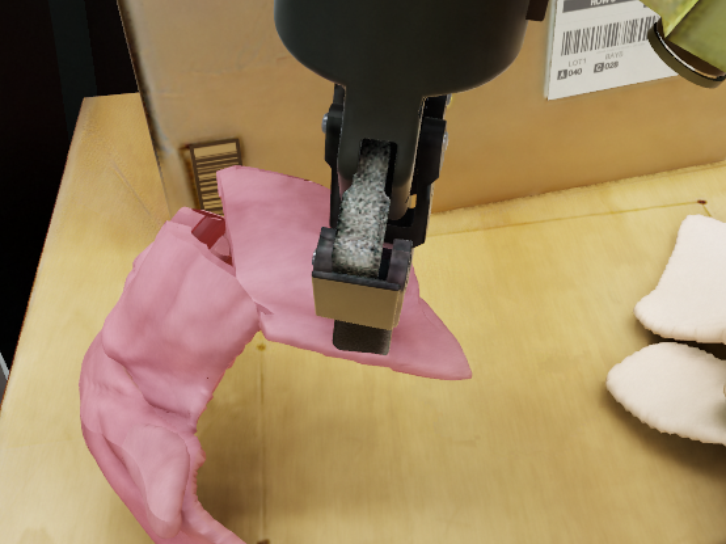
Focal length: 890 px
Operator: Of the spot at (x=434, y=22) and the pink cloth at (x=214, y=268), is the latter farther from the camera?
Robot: Yes.
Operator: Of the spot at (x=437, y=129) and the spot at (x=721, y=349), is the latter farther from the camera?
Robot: Yes.
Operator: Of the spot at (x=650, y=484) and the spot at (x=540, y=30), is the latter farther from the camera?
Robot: Yes.
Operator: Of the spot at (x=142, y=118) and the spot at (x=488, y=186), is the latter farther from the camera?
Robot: No.
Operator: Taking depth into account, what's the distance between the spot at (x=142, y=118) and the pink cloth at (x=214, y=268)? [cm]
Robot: 43.3
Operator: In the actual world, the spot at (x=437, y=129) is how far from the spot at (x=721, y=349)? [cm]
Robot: 31.5
